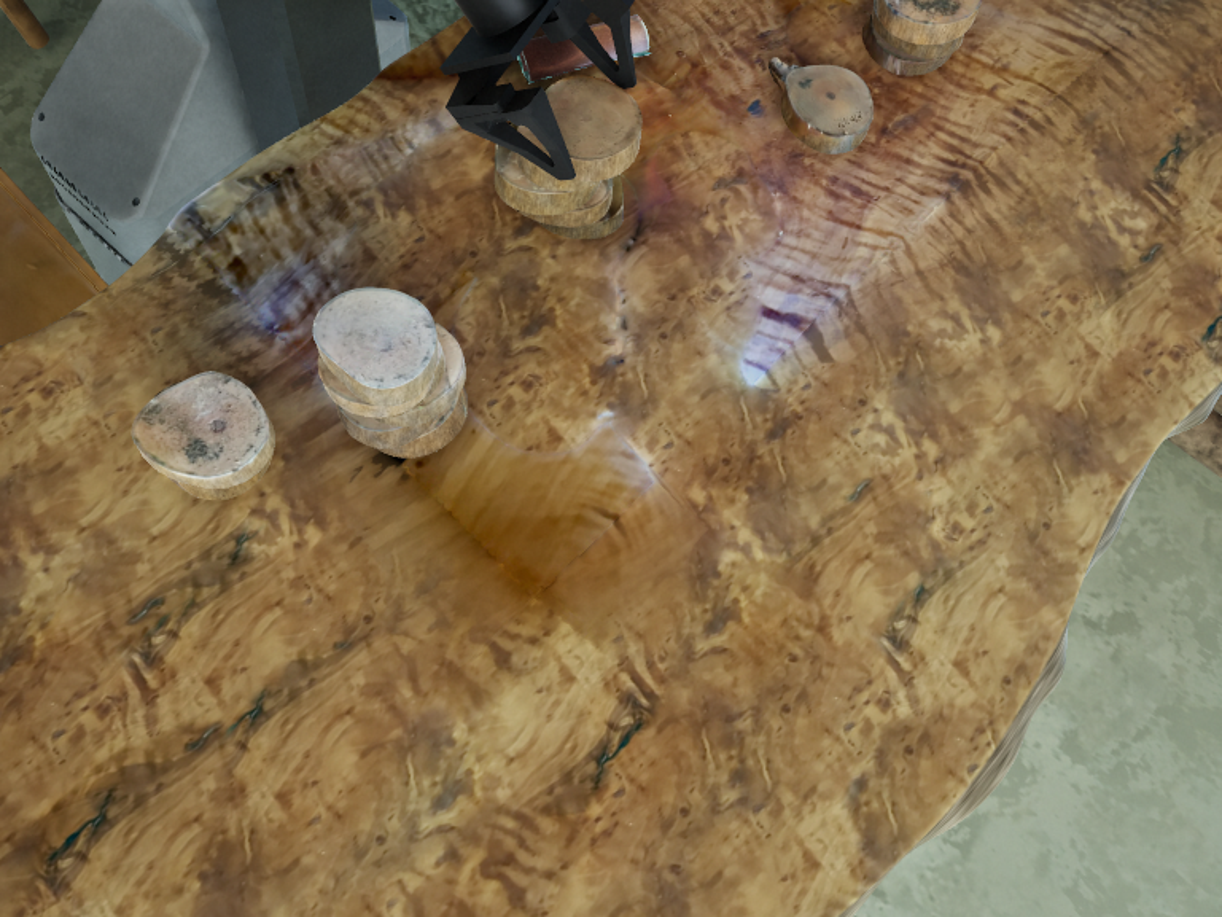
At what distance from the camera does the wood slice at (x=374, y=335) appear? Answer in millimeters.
Around 713 millimeters.

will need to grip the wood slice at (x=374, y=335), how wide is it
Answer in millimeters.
78 millimeters

